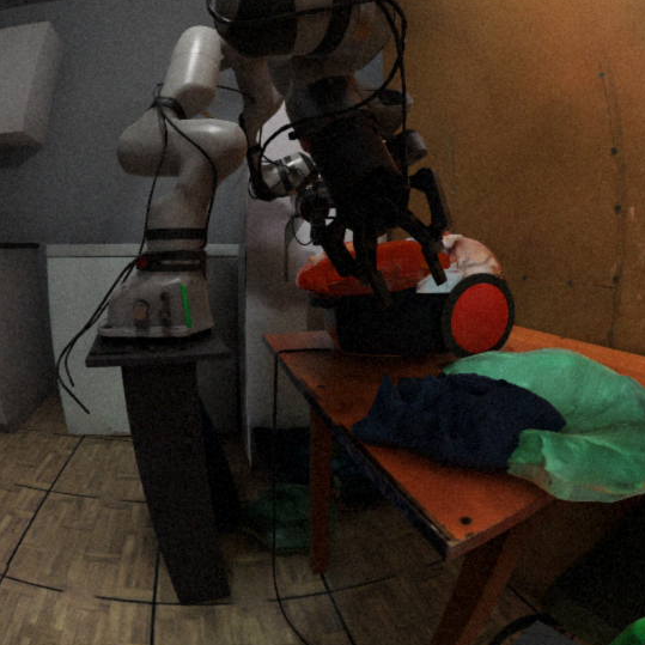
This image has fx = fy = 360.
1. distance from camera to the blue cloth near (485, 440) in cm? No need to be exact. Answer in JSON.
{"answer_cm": 26}
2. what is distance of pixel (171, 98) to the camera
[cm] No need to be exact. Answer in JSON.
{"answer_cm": 52}
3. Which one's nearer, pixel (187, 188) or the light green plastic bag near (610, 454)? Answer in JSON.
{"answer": "light green plastic bag near (610, 454)"}
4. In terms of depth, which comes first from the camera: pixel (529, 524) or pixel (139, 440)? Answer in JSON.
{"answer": "pixel (529, 524)"}
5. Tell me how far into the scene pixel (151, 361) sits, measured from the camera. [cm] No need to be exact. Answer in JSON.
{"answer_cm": 52}
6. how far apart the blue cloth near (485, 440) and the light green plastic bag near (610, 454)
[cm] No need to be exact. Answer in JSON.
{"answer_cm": 11}
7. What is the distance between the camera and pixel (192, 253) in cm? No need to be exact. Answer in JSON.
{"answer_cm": 59}
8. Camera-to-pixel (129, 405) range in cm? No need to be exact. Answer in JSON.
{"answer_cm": 56}
